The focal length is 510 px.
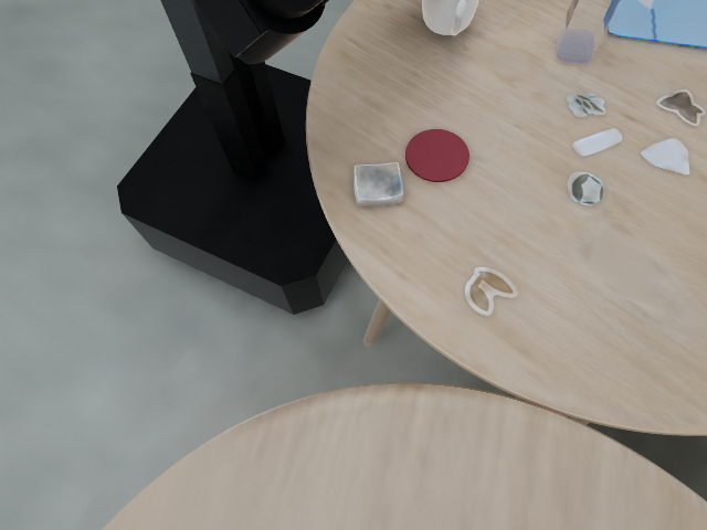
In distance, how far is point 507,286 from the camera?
0.64 metres

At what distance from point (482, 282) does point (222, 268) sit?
867 millimetres

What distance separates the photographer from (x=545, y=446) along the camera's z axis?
56.3 cm

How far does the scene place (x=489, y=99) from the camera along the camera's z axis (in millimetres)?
771

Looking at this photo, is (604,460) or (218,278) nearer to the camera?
(604,460)

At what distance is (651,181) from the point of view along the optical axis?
0.70 metres

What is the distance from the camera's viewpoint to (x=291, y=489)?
55.5cm

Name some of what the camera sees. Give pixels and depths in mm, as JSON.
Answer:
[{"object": "white paper scrap", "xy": [676, 151], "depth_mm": 716}, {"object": "brown sticker", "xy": [495, 285], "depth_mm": 642}, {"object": "red round coaster", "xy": [422, 158], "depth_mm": 724}]

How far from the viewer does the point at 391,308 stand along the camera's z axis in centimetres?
63.8

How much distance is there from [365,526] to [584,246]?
0.43 m

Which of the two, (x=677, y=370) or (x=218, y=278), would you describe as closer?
(x=677, y=370)

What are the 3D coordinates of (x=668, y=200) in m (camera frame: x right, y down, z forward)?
(0.422, -0.086, 0.687)

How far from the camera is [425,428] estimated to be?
1.889 ft

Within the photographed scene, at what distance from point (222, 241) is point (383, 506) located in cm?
88.6

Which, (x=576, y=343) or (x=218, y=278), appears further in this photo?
(x=218, y=278)

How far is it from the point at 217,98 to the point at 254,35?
70.1 centimetres

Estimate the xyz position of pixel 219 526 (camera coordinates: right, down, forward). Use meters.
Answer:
(-0.142, 0.276, 0.542)

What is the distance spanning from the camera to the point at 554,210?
687 millimetres
